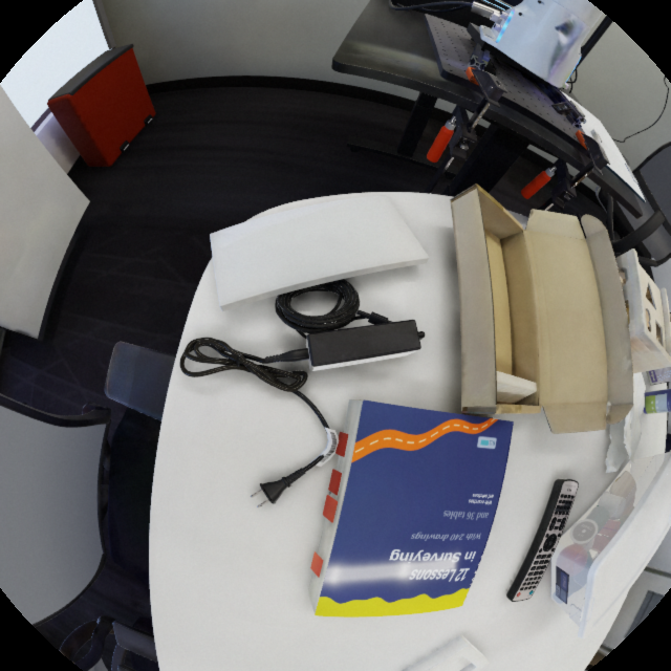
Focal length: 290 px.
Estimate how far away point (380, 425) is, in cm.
25.2
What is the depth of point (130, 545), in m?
0.420
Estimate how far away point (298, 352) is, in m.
0.271
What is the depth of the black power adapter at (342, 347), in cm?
28.5
